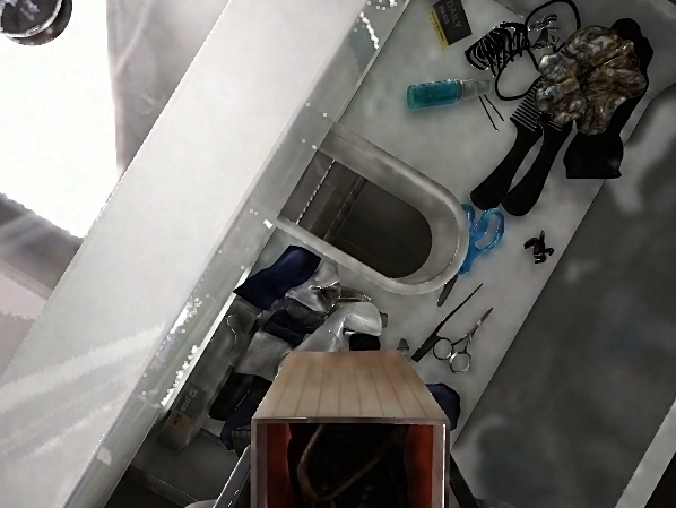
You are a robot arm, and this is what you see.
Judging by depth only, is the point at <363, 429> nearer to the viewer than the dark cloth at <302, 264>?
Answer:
yes
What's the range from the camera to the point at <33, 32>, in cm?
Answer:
25.5
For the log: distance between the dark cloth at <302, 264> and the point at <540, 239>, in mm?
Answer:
283
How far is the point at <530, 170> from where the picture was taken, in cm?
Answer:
39.6
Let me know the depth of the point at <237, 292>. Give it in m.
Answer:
0.361
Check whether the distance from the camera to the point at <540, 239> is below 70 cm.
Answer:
yes
